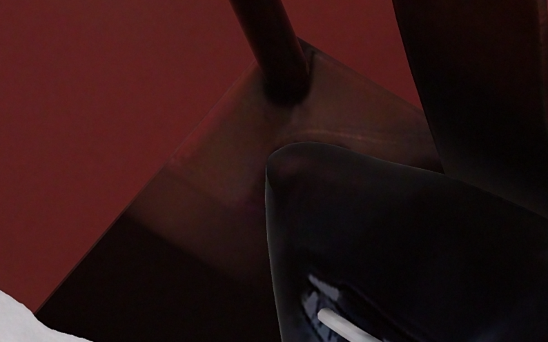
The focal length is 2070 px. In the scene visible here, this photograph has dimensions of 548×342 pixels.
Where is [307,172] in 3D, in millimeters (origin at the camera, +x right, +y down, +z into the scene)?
(21, 1, 1315)

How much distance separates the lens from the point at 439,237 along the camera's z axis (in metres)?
1.230

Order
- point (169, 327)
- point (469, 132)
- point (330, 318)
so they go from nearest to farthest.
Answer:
point (330, 318) → point (469, 132) → point (169, 327)

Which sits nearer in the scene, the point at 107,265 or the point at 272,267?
the point at 272,267

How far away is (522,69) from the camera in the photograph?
1.123 m

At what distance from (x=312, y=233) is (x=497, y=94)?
158 millimetres

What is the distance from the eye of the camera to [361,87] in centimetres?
139.6

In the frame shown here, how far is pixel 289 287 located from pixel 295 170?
0.320ft

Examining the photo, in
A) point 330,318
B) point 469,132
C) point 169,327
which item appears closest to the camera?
point 330,318

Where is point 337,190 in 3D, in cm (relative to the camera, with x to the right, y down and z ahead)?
(4.0, 1.2, 128.9)

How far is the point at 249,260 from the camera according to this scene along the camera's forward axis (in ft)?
4.437

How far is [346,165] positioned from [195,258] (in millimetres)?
121

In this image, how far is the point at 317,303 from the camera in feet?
4.017

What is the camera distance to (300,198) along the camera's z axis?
128.5cm

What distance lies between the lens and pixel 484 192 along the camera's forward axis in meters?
1.290

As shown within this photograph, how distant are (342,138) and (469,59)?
240 mm

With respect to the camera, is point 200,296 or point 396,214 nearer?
point 396,214

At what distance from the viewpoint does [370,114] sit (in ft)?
4.543

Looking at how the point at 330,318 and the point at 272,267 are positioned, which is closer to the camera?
the point at 330,318

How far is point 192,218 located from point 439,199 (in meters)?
0.189

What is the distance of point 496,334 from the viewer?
1149 millimetres

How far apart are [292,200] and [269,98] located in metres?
0.137

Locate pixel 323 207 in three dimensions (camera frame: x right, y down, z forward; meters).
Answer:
(0.030, 0.022, 1.272)
